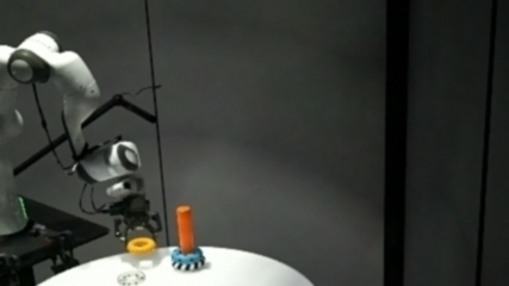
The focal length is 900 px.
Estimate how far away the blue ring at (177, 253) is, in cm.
275.8
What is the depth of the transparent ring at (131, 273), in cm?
270.0
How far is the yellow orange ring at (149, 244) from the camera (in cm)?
279.6
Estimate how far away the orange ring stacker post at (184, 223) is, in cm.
292.5
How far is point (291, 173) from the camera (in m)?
4.034
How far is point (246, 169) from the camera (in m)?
4.023
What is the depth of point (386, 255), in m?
4.194
